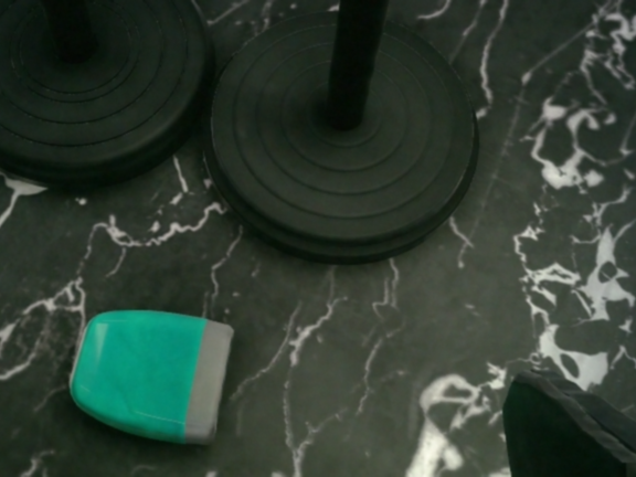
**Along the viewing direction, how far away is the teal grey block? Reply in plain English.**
Roughly 335 millimetres from the viewpoint.

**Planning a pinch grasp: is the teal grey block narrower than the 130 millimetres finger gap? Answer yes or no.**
Yes.

